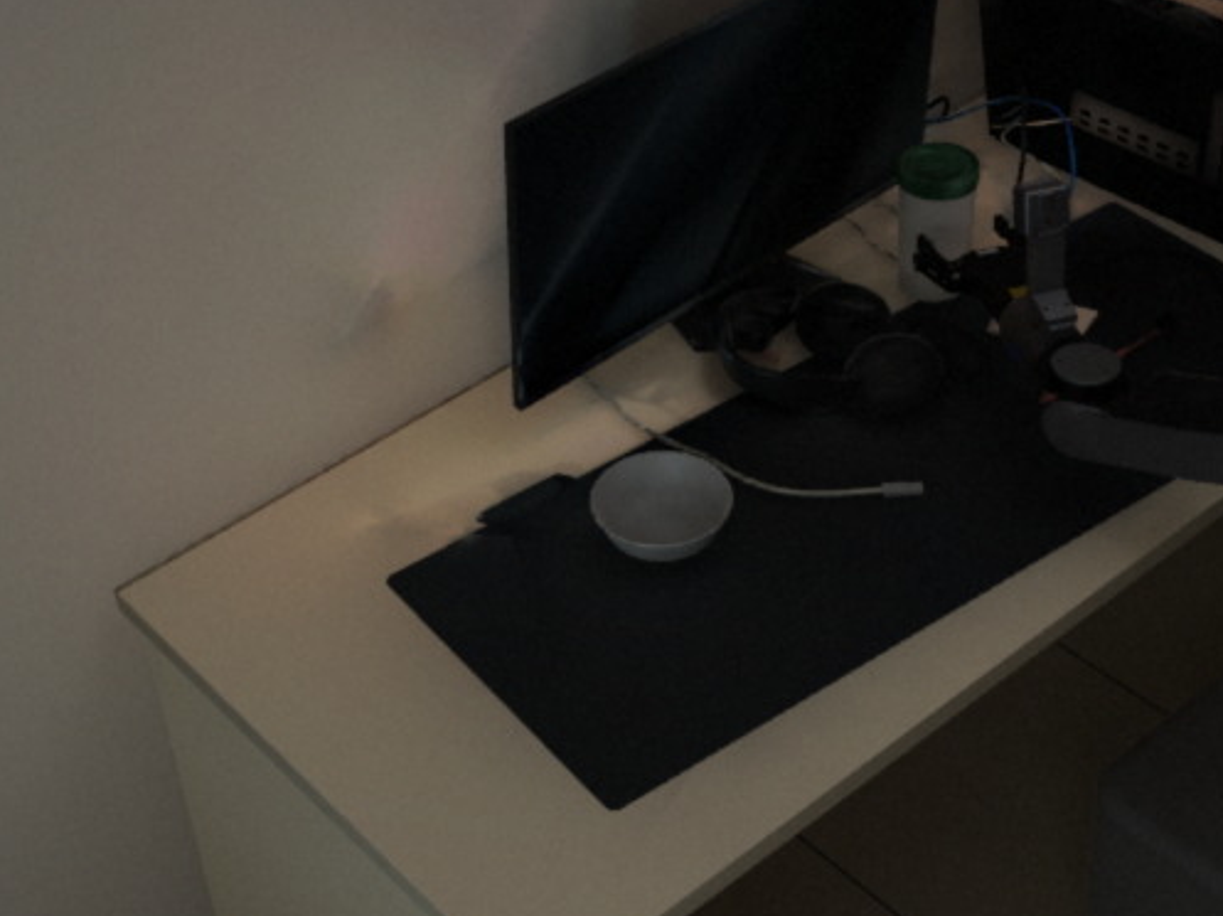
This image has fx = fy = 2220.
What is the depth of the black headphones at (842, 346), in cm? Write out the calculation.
Actual size: about 22.2 cm
Edges: (711, 327), (942, 361)
Size in the image = sqrt((942 - 711)^2 + (361 - 327)^2) = 233 px
Distance from the camera = focal length * actual size / size in the image = 2220 * 22.2 / 233 = 211.5 cm
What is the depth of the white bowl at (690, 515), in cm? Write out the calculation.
Actual size: about 12.5 cm
Edges: (590, 506), (732, 506)
Size in the image = 732 - 590 = 142 px
Distance from the camera = focal length * actual size / size in the image = 2220 * 12.5 / 142 = 195.4 cm
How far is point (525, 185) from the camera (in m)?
1.928
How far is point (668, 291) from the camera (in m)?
2.128
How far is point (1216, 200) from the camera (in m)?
2.230
